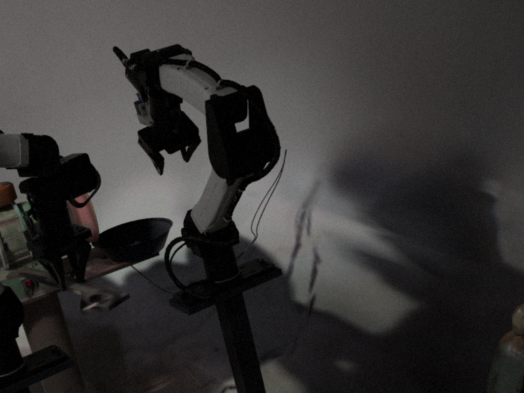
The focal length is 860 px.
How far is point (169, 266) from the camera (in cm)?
157.4
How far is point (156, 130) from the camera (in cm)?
161.0
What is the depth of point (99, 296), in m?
1.466
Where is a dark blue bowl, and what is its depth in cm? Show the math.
Pixel: (145, 230)
Edge pixels: (98, 249), (169, 232)
Size in pixels = √((169 - 98)² + (249 - 232)²) = 73 px
True size ≈ 16.2 cm
Distance = focal length × true size / size in pixels = 860 × 16.2 / 73 = 190.8 cm
